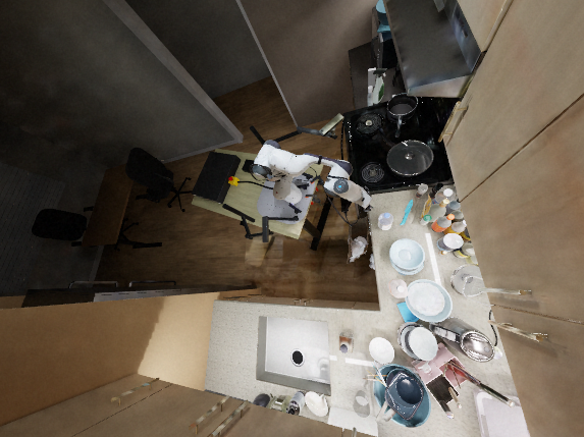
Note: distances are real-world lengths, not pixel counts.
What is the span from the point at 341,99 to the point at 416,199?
5.863 feet

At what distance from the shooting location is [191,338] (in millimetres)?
1475

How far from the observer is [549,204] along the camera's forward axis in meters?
0.441

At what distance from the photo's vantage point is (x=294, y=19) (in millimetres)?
1701

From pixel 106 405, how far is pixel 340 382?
1177 mm

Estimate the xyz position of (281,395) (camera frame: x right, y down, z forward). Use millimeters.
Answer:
(-79, 1159, 1373)

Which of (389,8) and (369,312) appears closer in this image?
(389,8)

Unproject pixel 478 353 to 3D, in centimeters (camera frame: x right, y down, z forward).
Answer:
(80.8, 58.6, 95.2)

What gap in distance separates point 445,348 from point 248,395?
4.204ft

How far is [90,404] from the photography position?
818mm

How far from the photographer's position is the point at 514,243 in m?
0.561

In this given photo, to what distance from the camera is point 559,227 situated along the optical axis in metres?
0.430

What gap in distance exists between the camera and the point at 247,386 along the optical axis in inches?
57.38

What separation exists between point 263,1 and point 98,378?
8.954ft

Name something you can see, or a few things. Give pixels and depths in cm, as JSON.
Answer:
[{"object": "pink knife block", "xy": [439, 386], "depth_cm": 97.2}, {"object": "electric kettle", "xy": [473, 342], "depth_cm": 96.0}, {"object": "white bowl", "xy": [421, 339], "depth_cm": 117.5}, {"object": "large blue bowl", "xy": [421, 417], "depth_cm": 107.3}, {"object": "light blue bowl", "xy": [407, 252], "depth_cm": 134.5}]

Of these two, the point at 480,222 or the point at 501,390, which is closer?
the point at 480,222

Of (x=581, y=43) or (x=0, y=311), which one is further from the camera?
(x=0, y=311)

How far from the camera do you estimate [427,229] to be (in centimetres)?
134.7
